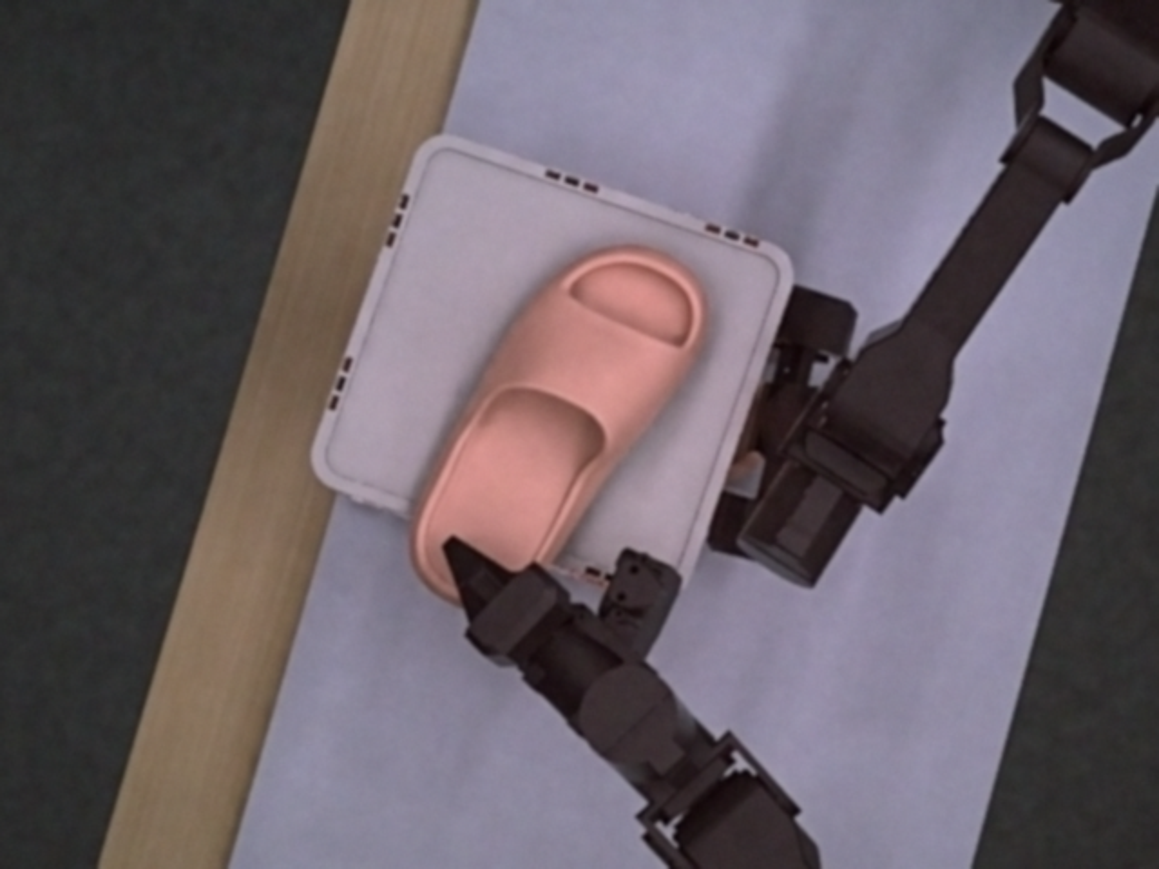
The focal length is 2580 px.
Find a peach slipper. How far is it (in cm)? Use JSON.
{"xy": [622, 344], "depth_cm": 160.6}
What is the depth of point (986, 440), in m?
1.84
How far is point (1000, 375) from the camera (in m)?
1.84
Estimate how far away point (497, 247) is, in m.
1.67
